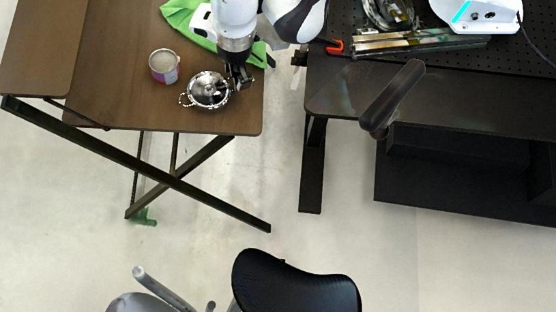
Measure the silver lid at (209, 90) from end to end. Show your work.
Real span ≈ 9.8 cm
Endpoints: (187, 90), (230, 90)
Apparent span = 230 - 187 = 43 px
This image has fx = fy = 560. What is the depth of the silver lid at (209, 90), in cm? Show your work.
Depth = focal length * real span / apparent span = 560 * 9.8 / 43 = 127.6 cm
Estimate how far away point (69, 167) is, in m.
1.929
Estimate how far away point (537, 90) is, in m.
1.321
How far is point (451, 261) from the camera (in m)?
1.931
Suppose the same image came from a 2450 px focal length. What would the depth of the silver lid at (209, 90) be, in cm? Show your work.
Depth = focal length * real span / apparent span = 2450 * 9.8 / 43 = 558.4 cm
